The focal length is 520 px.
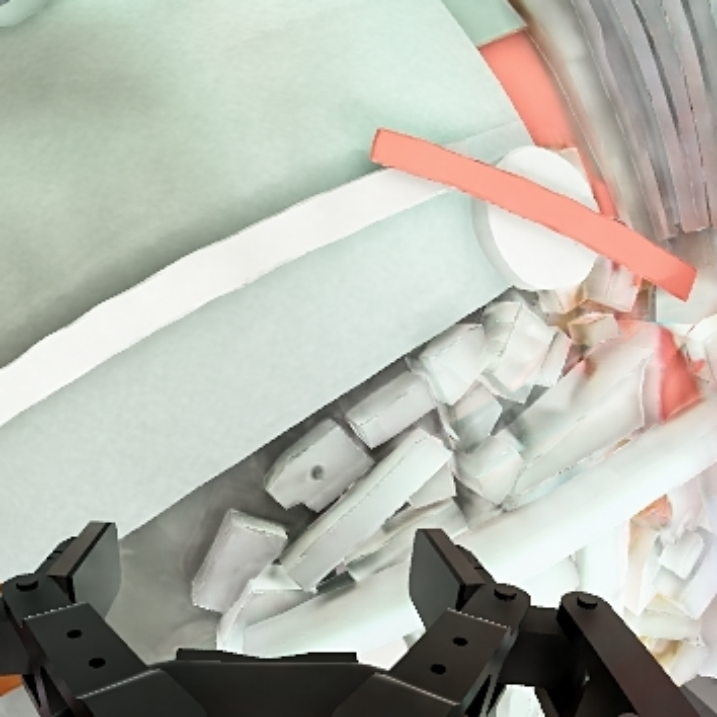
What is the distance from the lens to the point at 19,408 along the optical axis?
187mm

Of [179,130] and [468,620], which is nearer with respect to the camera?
[468,620]

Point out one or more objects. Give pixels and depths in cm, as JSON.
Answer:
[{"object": "long white bar", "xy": [248, 250], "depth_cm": 21.2}, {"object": "thin salmon-red strip", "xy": [438, 158], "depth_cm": 22.0}, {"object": "long white foam rod", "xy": [527, 531], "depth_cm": 22.8}]

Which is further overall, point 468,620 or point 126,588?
point 126,588

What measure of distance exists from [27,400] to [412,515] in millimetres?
199

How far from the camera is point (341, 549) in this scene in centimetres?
23.6

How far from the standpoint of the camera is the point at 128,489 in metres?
0.221

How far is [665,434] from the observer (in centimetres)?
25.0

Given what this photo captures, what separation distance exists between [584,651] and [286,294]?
191 millimetres

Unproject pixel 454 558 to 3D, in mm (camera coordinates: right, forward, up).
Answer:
(25, 120, -47)

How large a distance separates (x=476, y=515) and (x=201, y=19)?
308 mm

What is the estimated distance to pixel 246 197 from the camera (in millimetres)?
229

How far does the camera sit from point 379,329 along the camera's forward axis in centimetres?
25.1

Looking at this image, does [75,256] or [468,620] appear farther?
[75,256]

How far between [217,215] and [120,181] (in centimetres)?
4.8

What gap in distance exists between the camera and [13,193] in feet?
0.644

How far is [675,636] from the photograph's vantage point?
0.315m

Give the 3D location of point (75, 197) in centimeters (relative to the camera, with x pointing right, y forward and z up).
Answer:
(-12.2, 20.6, 7.9)
